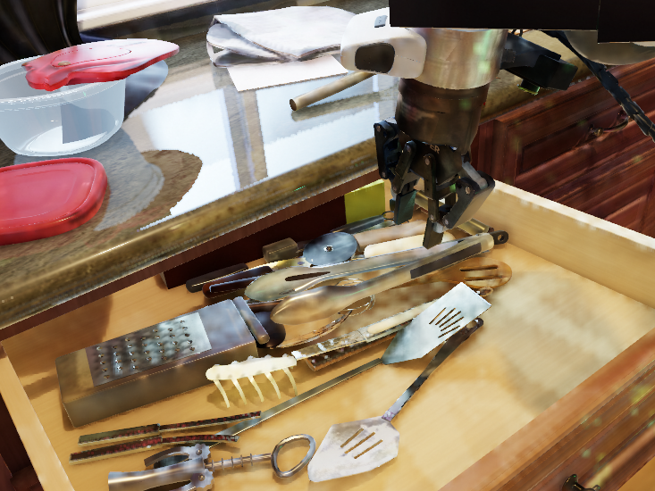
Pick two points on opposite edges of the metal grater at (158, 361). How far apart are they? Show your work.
Real span ≈ 19.7 cm
Endpoints: (60, 395), (262, 326)
Span in pixels = √((262 − 60)² + (395 − 326)²) = 213 px
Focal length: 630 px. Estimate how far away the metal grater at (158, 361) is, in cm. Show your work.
Distance from the camera = focal length × real span ÷ span in pixels = 630 × 19.7 ÷ 213 = 58.3 cm
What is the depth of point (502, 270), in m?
0.726
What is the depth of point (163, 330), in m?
0.640
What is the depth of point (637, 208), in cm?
115.6
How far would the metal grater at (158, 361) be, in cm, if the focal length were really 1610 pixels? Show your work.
Distance from the camera = focal length × real span ÷ span in pixels = 1610 × 19.7 ÷ 213 = 148.9 cm
